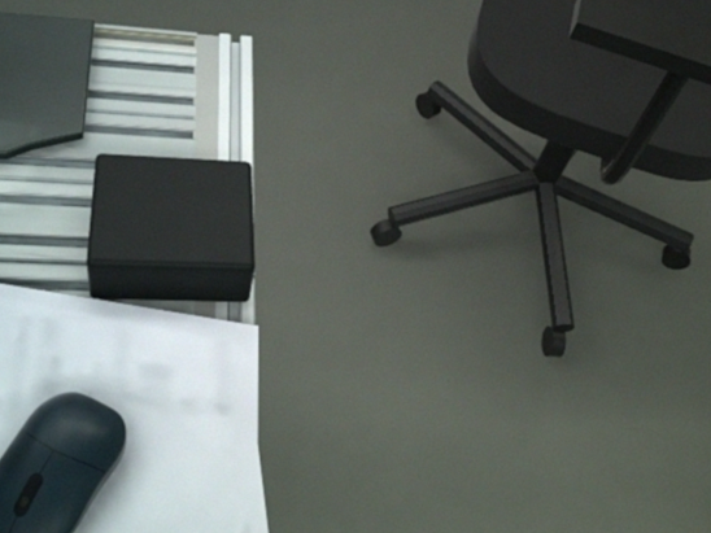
1. What depth does the camera see the black box at <173, 245> at in inches? A rough figure will do. Digits only.
26
2. Give me the range from the camera to the dark computer mouse at <75, 451>. Give it in inches. A rough figure will do. Digits only.
22
3. Is the camera closer to the spot at pixel <179, 409> than to the spot at pixel <321, 57>? (Y/N)
Y
